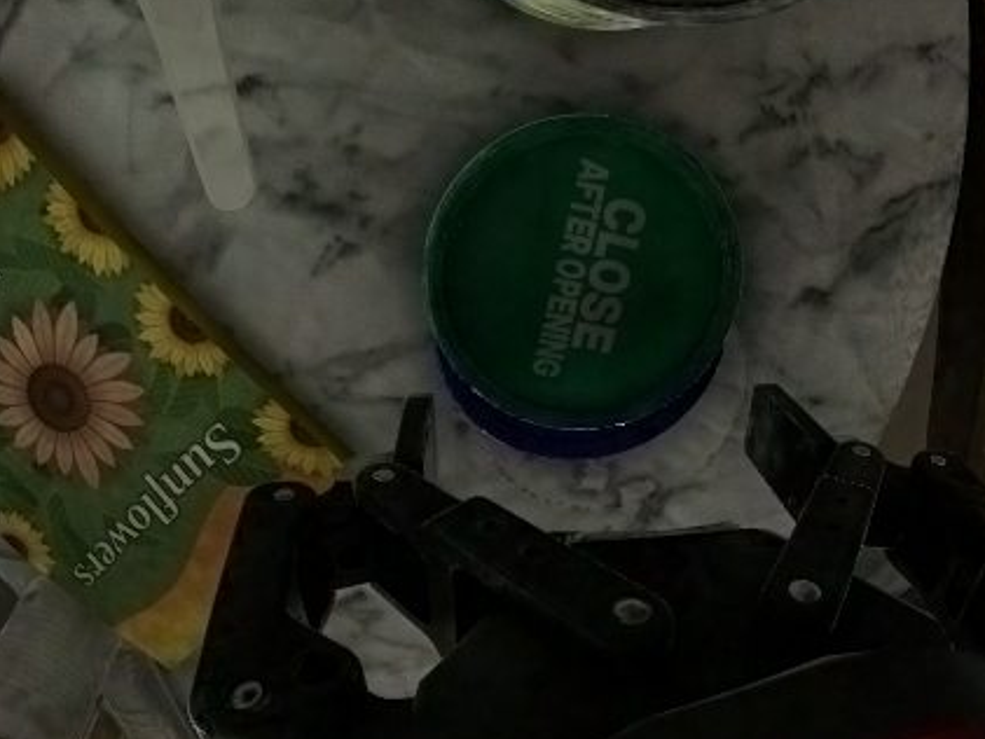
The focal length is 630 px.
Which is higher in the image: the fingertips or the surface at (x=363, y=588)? In the image, the fingertips appear higher than the surface at (x=363, y=588).
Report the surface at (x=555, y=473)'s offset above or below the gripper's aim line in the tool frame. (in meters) It's 0.037 m down in the gripper's frame.
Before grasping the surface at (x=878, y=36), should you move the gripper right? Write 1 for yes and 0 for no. 1
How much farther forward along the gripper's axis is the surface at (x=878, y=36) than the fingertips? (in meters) It's 0.007 m.
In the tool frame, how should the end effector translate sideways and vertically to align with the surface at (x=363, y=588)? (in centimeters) You'd move 7.5 cm left and 9.2 cm down.
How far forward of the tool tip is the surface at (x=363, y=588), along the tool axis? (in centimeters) Around 2.4 cm to go.
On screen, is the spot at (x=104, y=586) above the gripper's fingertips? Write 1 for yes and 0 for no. 0.
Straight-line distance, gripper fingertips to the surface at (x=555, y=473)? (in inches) 1.7 in, roughly.
